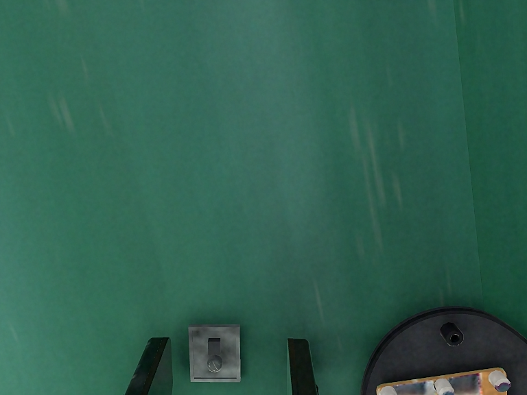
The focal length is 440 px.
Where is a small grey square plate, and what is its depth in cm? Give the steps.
Location: (215, 347)
Edge pixels: (189, 353), (240, 353)
Span in pixels = 240 - 189 = 51 px
Real span ~ 1.7 cm
Distance from the camera = focal length * real span / span in pixels = 440 * 1.7 / 51 = 14.7 cm
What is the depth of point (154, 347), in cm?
13.5
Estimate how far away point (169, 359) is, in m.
0.142
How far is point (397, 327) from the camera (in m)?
0.147
